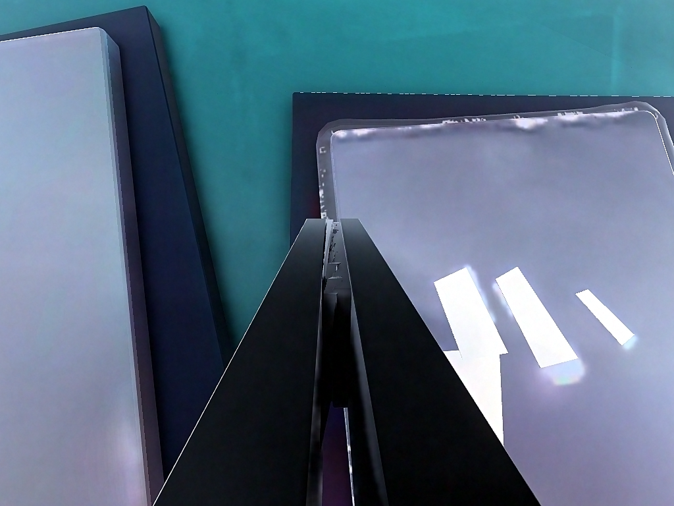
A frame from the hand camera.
* **the surface at <355, 22> depth value:** 20.2 centimetres
* **estimated depth of the surface at <178, 431>:** 13.7 centimetres
* **sensor-to-surface at <251, 207> distance:** 17.5 centimetres
* **the surface at <212, 327>–the surface at <668, 292> distance:** 27.6 centimetres
